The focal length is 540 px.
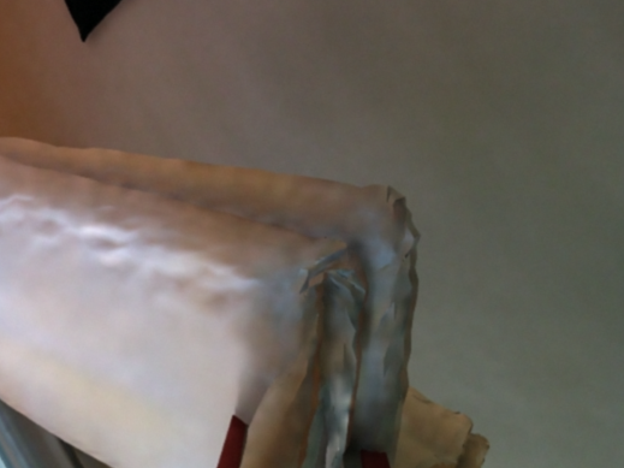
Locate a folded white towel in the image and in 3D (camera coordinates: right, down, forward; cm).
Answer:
(272,265), at (-0.6, 0.5, 8.8)

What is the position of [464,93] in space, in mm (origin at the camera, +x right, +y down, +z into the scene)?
(60, -56, 214)

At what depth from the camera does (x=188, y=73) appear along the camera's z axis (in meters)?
0.30

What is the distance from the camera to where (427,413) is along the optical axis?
171 mm

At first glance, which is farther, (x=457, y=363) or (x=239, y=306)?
(x=457, y=363)

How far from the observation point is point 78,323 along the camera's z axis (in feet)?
0.42

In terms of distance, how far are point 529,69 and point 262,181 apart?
0.473 ft

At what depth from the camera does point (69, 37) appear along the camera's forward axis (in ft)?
1.19

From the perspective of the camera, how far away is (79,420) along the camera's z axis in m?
0.14

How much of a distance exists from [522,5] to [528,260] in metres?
0.10

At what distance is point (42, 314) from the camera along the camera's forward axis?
0.13 meters

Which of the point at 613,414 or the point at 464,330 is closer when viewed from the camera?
the point at 613,414

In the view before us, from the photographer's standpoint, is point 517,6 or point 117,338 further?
point 517,6

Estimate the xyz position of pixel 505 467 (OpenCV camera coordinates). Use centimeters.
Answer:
(9.1, 11.0, 25.2)

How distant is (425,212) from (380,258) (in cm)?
16.1

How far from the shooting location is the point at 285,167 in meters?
0.28

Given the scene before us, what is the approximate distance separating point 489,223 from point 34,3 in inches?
13.56

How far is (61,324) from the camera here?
13.1 centimetres
